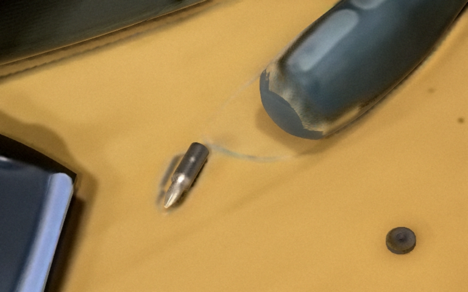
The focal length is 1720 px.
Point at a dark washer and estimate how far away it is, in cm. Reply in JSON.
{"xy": [401, 245], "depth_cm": 51.8}
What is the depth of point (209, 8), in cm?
60.0
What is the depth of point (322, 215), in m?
0.53
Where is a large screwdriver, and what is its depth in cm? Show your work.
Location: (334, 86)
Opposite edges: (328, 10), (393, 88)
Size in pixels = sqrt((393 - 328)^2 + (88 - 10)^2) = 102 px
Actual size ≈ 3.3 cm
Distance from the camera = focal length * actual size / size in pixels = 1720 * 3.3 / 102 = 55.6 cm
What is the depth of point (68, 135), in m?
0.57
